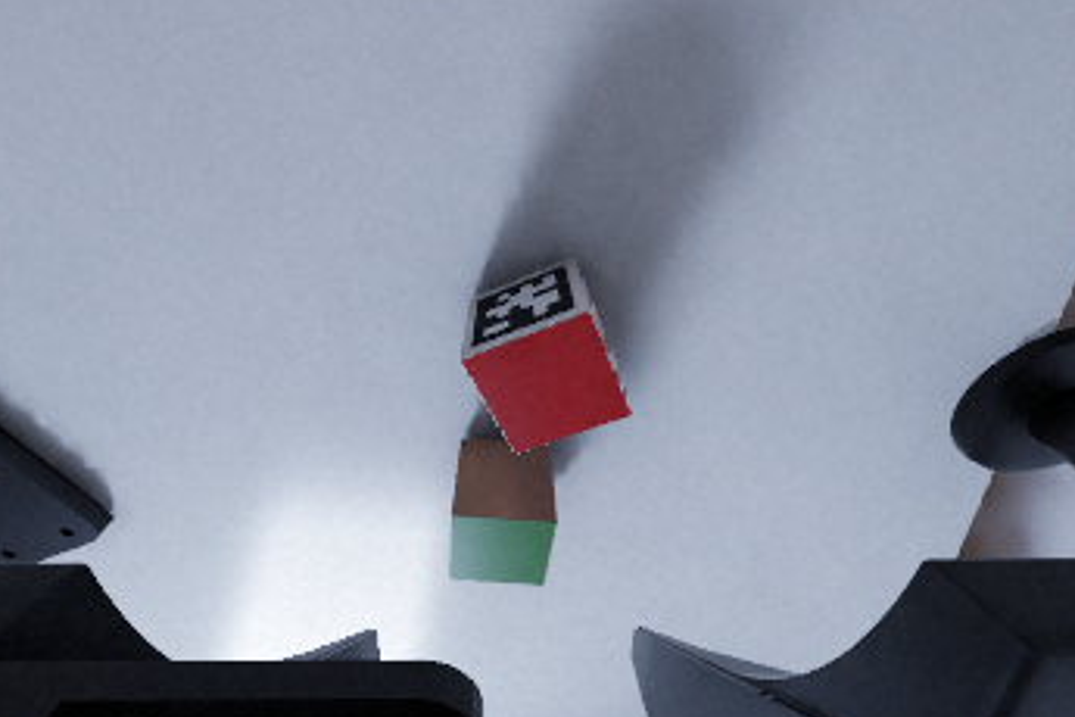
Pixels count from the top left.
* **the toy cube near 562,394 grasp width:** 4.1 cm.
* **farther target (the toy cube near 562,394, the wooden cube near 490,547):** The wooden cube.
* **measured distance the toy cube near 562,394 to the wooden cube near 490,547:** 7.4 cm.
